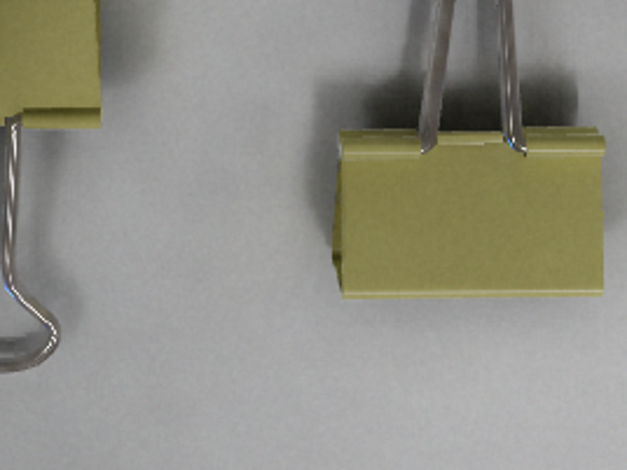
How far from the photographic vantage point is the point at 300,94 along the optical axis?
145mm

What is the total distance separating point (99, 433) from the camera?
0.160m

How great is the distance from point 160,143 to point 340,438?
0.132 feet

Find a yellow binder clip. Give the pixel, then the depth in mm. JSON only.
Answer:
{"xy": [398, 197], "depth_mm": 142}

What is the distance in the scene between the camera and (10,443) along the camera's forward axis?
0.525 feet

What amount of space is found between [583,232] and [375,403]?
0.105 feet

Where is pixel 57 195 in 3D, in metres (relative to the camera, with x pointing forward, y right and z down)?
(0.148, -0.026, -0.004)

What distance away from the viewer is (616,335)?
0.526 ft

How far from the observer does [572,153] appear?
0.467 feet

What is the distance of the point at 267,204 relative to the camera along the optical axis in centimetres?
15.0

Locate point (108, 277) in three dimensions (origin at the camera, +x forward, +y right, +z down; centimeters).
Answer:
(15.2, -2.2, 0.5)

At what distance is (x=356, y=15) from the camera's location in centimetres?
14.2

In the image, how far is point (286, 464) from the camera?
16.4 cm
